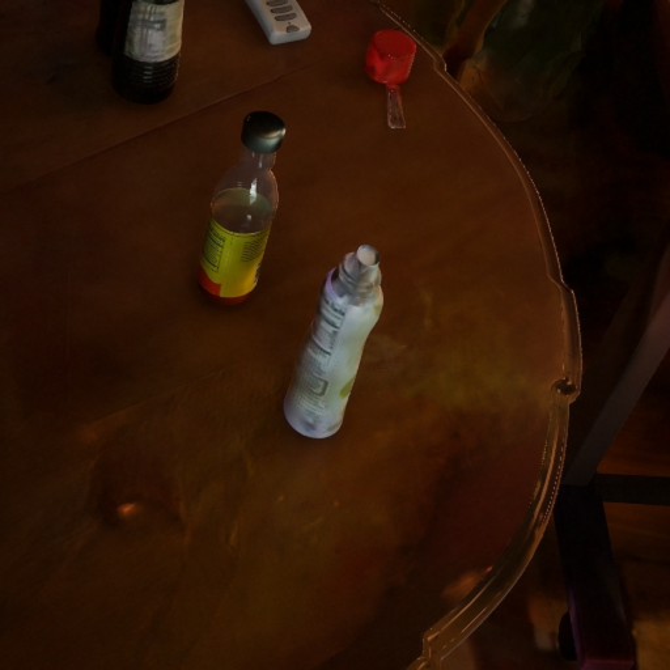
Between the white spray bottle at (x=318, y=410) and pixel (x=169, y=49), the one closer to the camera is the white spray bottle at (x=318, y=410).
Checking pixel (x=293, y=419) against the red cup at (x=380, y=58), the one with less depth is pixel (x=293, y=419).
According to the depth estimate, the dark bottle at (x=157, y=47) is 1.5 meters from the camera.
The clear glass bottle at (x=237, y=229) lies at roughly 1.3 meters from the camera.
